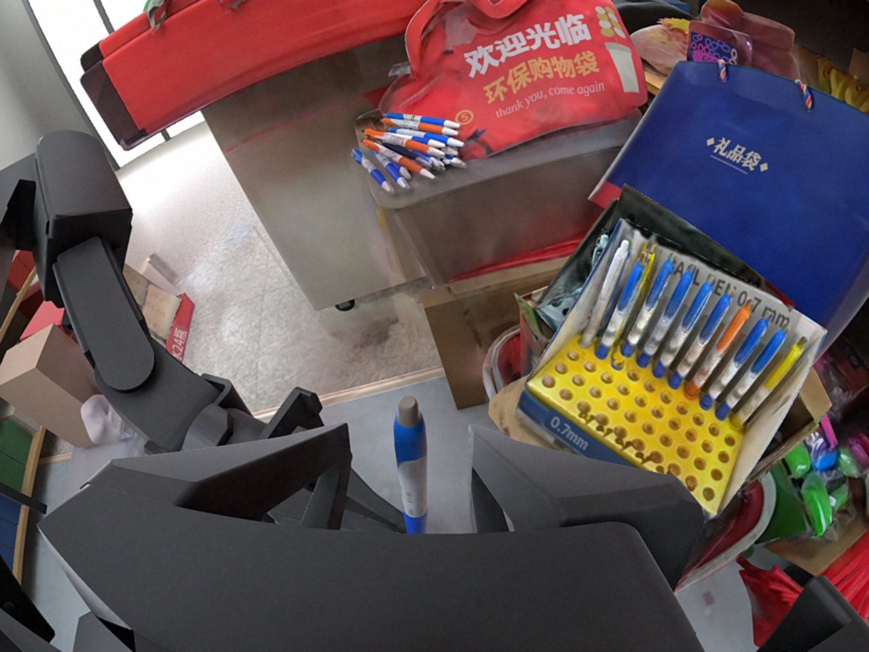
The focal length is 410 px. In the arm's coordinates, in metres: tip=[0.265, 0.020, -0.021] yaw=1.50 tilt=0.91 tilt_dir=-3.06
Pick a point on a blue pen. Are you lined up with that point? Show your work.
Blue pen: pixel (417, 490)
Spot straight below the gripper: (425, 467)
Error right in the image ~ -0.003 m
Error up in the image ~ -0.007 m
Image right, in the arm's axes = (cos(yaw), sin(yaw)) = (cos(1.50), sin(1.50)) = (0.071, 0.997)
Image up, in the arm's axes = (-sin(yaw), cos(yaw)) = (-0.997, 0.071)
Move = error right * image right + error up * image up = -0.003 * (0.071, 0.997) + (-0.007) * (-0.997, 0.071) = (0.007, -0.003) m
Target = tip + move = (0.265, 0.020) + (0.007, -0.003) = (0.272, 0.017) m
Length of the move = sqrt(0.007**2 + (-0.003)**2) = 0.008 m
Lined up (within 0.02 m)? 0.008 < 0.02, so yes
